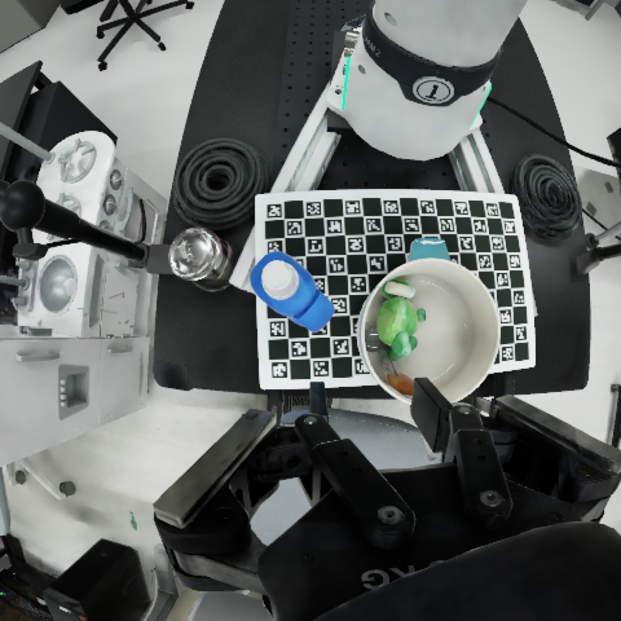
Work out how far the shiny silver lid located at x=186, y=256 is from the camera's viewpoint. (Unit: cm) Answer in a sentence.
The depth is 32.0 cm.
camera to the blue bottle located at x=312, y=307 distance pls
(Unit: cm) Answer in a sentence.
It's about 23.7 cm away.
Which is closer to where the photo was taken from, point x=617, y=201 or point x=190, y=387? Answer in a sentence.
I'd say point x=190, y=387.
